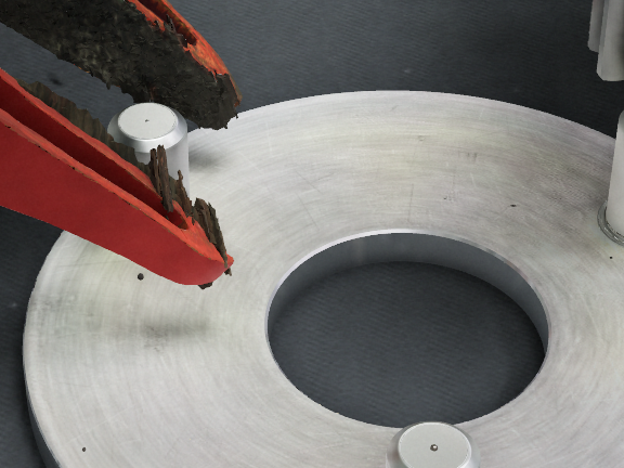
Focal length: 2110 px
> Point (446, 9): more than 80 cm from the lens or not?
Nope
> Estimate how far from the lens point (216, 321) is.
37.8 cm
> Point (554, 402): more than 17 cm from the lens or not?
Yep
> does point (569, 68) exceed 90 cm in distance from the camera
Nope
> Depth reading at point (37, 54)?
45.0 cm
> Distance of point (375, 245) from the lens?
39.9 cm
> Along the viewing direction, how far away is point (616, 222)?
39.4 cm
